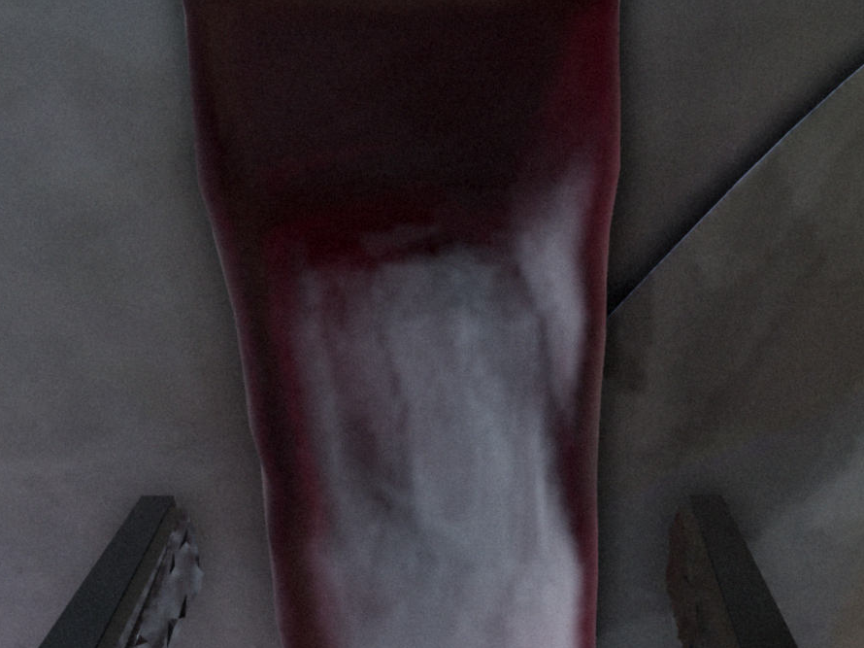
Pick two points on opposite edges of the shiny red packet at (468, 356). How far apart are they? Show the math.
True span: about 4.2 cm
Opposite edges: (240, 355), (603, 358)
Span in the image = sqrt((603 - 240)^2 + (358 - 355)^2) = 363 px
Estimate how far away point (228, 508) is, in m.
0.129
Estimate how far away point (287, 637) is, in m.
0.107
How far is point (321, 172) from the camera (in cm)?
7.2
